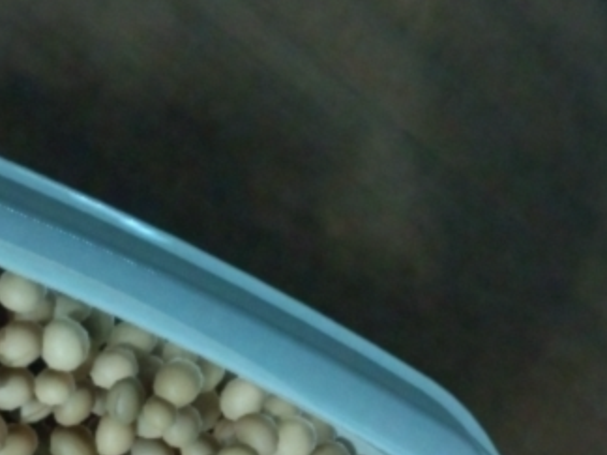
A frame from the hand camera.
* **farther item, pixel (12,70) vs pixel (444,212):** pixel (444,212)
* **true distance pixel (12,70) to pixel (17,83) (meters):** 0.003
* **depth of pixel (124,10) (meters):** 0.160
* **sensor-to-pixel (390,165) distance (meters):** 0.178
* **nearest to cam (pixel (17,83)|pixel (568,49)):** pixel (17,83)
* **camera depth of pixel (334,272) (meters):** 0.178
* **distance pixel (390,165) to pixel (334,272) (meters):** 0.026
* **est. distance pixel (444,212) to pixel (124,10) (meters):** 0.080
